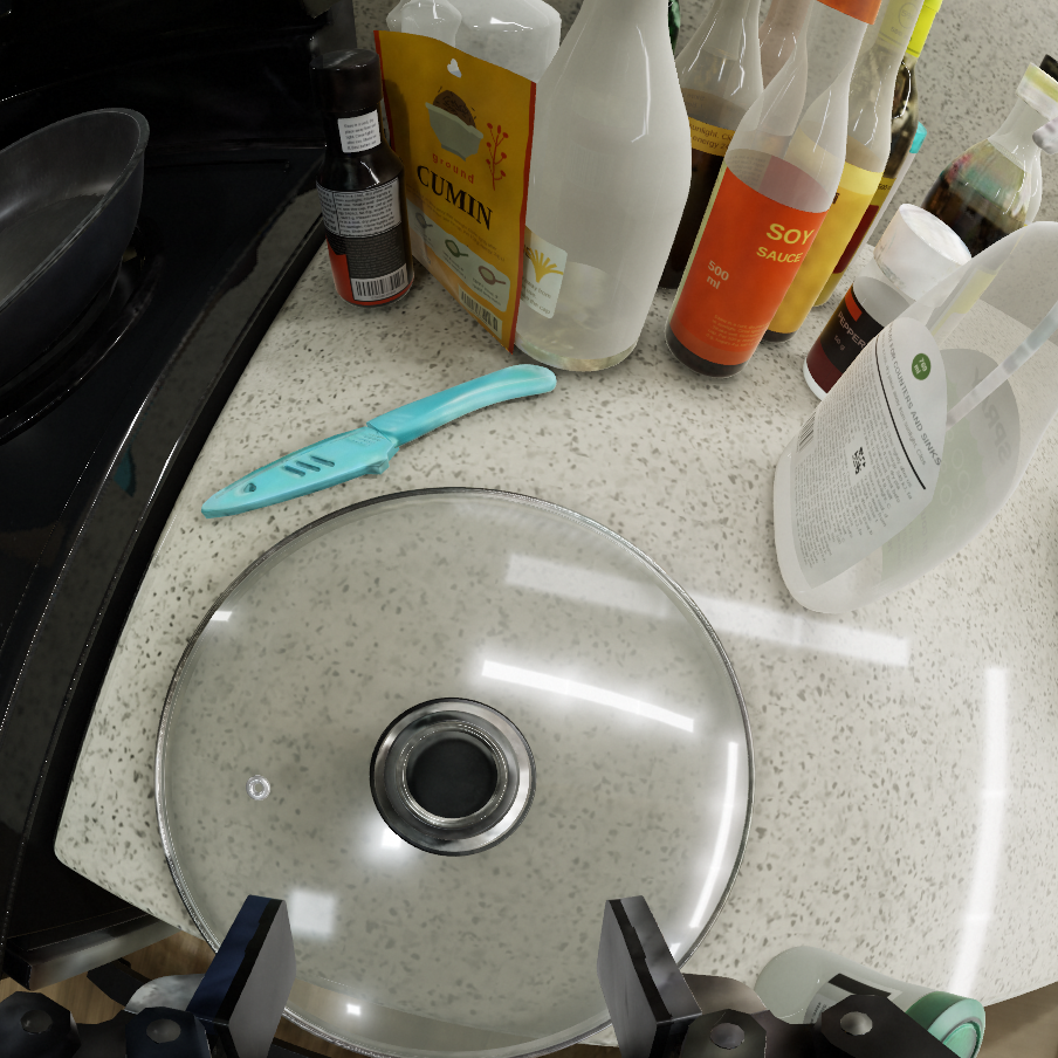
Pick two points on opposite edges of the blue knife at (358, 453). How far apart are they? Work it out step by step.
True span ≈ 20.0 cm
Edge pixels: (206, 518), (552, 372)
Span in the image = sqrt((552 - 206)^2 + (518 - 372)^2) = 376 px
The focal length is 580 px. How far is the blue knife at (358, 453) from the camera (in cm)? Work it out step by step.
Depth = focal length * true span / span in the image = 580 * 20.0 / 376 = 30.9 cm
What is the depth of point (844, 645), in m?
0.246
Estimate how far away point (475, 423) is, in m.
0.306
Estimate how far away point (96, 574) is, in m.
0.236
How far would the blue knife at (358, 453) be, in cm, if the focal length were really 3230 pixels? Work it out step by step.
Depth = focal length * true span / span in the image = 3230 * 20.0 / 376 = 171.8 cm
